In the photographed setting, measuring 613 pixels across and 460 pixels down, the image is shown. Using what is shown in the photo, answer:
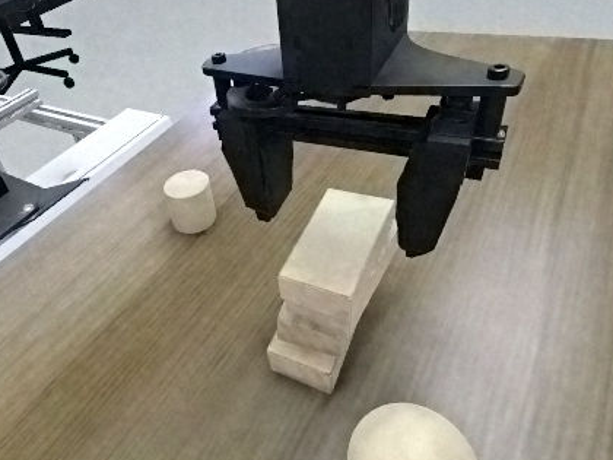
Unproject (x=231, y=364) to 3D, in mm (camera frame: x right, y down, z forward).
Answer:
(-40, 63, 232)

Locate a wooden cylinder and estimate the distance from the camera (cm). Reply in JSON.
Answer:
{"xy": [187, 184], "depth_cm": 28.9}

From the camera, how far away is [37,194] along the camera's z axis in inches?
13.87

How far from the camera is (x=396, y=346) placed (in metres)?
0.24

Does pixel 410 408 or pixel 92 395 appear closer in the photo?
pixel 410 408

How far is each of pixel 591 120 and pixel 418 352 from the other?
0.23 meters

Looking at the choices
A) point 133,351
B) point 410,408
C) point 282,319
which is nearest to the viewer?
point 410,408

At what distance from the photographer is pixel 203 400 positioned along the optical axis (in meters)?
0.22

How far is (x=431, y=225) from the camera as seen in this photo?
0.17m

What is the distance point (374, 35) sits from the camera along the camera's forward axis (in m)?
0.14

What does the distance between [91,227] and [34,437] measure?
145 millimetres

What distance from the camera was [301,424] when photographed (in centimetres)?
21.2

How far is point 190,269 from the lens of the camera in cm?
27.7

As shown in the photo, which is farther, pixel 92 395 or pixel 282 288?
pixel 92 395

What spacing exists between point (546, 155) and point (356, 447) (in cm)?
24.8

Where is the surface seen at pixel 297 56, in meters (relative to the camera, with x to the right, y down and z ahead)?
(-0.005, -0.055, 0.147)

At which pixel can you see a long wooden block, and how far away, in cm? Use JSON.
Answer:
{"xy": [292, 364], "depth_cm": 21.8}

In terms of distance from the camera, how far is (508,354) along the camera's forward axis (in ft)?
0.78

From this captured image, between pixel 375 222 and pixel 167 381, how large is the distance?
0.400ft
